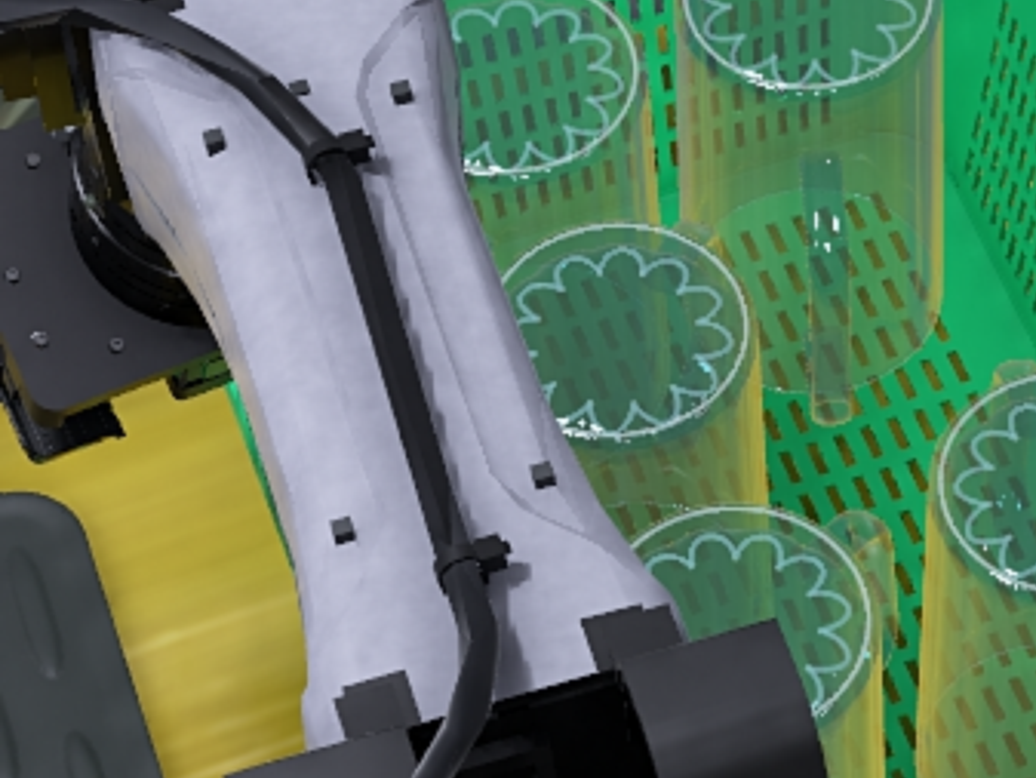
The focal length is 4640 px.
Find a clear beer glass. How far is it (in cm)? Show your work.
Pixel: (853, 103)
Edges: (679, 162), (943, 157)
Size in pixels = √((943 - 679)² + (162 - 157)²) = 264 px
True size ≈ 7.3 cm
Distance from the camera = focal length · true size / size in pixels = 4640 · 7.3 / 264 = 128.3 cm
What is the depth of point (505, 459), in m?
0.764
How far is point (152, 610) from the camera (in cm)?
129.0
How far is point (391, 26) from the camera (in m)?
0.829
